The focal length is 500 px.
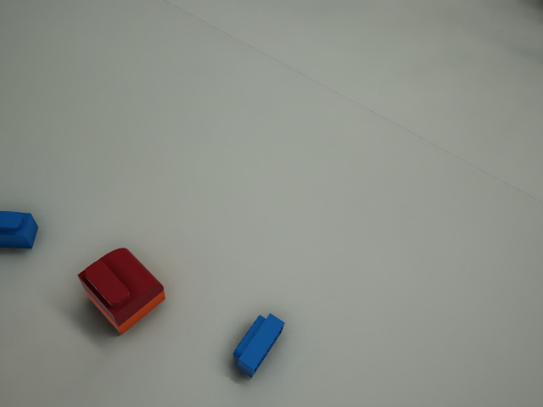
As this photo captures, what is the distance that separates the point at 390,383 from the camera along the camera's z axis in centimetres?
27.8

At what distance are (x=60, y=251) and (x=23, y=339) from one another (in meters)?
0.054

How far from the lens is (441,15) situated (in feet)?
1.548

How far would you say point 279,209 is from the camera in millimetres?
333

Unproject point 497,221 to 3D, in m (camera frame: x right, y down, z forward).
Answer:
(0.156, 0.013, 0.347)

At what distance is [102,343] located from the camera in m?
0.273

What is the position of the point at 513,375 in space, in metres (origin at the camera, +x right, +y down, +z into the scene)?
(0.139, 0.098, 0.288)

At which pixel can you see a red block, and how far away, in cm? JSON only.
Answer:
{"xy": [108, 279], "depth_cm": 25.7}

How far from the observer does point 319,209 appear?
33.6 centimetres

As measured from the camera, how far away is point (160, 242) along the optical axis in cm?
31.0

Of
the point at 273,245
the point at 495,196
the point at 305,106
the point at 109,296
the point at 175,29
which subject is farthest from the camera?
the point at 175,29

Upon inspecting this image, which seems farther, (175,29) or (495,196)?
(175,29)

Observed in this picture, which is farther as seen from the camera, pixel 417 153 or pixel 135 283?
pixel 417 153

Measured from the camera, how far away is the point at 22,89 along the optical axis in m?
0.366

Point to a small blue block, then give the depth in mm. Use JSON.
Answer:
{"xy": [265, 335], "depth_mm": 269}

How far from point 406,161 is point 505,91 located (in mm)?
129

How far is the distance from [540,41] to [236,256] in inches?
14.23

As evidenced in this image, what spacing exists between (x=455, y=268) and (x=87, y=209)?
0.237 metres

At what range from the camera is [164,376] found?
10.50 inches
